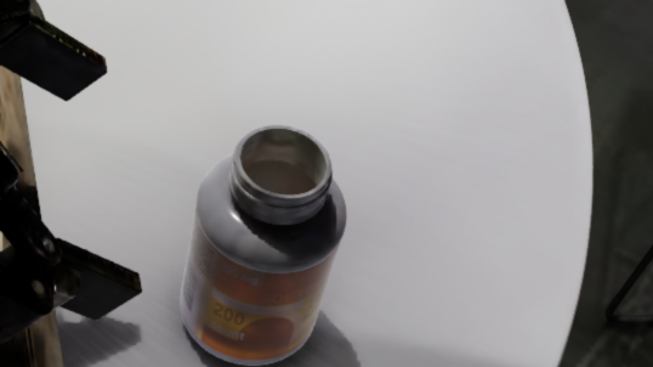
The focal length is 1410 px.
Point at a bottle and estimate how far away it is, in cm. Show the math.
Position in the image: (231, 310)
Opposite edges: (193, 223), (332, 267)
Span in pixels = sqrt((332 - 193)^2 + (267 - 223)^2) = 146 px
Physical span ≈ 5.4 cm
Distance = focal length * physical span / span in pixels = 1410 * 5.4 / 146 = 52.2 cm
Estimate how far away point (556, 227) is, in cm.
64.4
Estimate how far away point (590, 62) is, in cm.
229.6
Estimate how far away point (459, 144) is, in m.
0.664
